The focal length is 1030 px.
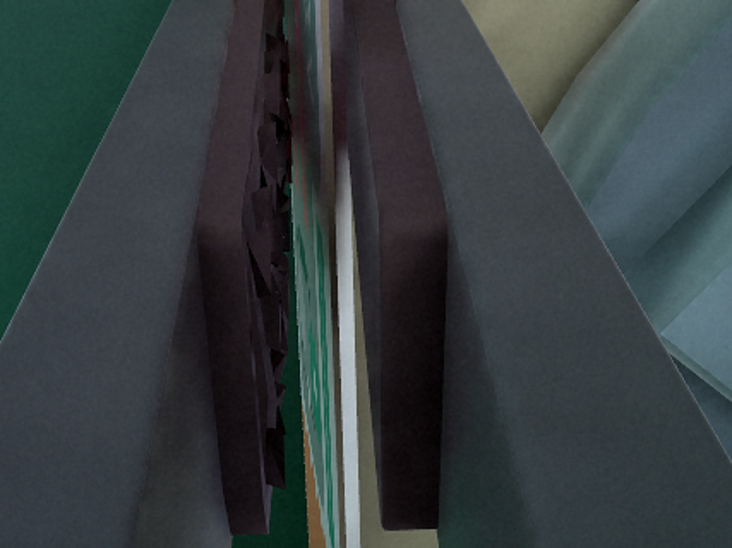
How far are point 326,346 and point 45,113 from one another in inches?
2.63

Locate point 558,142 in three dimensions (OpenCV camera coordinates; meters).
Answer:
(0.019, -0.013, 0.102)

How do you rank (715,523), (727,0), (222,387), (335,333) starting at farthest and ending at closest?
(727,0)
(335,333)
(222,387)
(715,523)

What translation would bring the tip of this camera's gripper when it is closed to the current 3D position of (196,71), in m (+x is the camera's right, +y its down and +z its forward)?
(-0.005, 0.011, -0.037)

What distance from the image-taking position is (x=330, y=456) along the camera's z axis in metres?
0.080

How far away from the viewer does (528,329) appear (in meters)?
0.037

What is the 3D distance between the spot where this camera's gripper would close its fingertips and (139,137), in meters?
0.048

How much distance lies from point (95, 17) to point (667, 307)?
0.075 m

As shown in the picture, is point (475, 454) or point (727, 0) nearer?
point (475, 454)

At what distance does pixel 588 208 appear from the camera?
93 mm

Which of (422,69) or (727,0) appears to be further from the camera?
(727,0)

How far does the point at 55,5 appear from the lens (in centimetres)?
12.1

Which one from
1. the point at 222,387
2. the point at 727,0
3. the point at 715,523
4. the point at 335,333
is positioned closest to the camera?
the point at 715,523

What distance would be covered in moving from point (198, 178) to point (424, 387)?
0.048 ft

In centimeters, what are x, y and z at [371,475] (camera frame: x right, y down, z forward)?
(0.1, 2.4, 12.3)

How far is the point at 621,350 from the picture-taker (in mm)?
35

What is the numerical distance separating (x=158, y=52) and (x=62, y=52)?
6.7 centimetres

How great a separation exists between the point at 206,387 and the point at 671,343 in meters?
0.053

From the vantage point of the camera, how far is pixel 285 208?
0.078 meters

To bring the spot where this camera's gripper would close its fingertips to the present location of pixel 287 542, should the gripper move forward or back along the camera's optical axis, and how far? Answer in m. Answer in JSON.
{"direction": "forward", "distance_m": 0.054}

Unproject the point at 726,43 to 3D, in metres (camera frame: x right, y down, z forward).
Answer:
(0.031, -0.020, 0.090)

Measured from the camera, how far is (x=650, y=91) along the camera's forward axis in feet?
0.299

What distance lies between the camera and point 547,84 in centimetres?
10.8

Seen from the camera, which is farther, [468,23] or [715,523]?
[468,23]

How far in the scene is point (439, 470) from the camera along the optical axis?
5.2 centimetres
